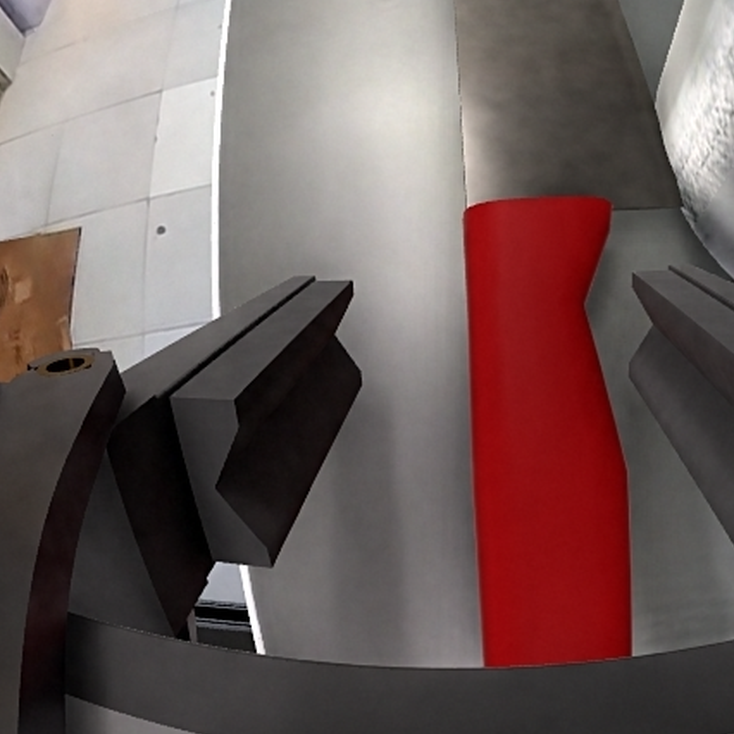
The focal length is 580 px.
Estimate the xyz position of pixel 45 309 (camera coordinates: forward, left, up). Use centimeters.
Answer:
(117.1, 72.8, 9.8)

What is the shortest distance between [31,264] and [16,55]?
0.78 m

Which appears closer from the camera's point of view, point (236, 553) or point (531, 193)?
point (236, 553)

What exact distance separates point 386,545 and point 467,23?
13.9cm

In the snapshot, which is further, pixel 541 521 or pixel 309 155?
pixel 309 155

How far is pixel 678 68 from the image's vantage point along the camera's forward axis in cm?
10.4

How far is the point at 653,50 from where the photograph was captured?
0.14 metres

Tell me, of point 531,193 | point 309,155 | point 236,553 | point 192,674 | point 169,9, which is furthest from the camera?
point 169,9

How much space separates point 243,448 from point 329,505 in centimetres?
6.5

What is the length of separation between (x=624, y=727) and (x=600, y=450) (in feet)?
0.29

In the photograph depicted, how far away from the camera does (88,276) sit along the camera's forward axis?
1169 millimetres

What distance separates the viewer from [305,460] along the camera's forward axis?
8.0 cm

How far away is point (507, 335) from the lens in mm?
109

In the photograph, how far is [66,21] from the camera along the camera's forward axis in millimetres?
1408

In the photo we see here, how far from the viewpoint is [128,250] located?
1.16 m

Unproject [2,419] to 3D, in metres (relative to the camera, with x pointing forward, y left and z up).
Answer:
(0.039, 0.028, -0.005)

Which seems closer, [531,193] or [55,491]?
[55,491]

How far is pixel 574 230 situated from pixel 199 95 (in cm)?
133.3

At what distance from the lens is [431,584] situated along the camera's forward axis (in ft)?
0.40

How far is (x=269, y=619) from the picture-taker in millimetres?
128

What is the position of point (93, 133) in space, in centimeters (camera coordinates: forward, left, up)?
(126.1, 70.7, 53.9)

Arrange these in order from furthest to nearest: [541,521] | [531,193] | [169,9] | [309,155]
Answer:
[169,9], [309,155], [531,193], [541,521]
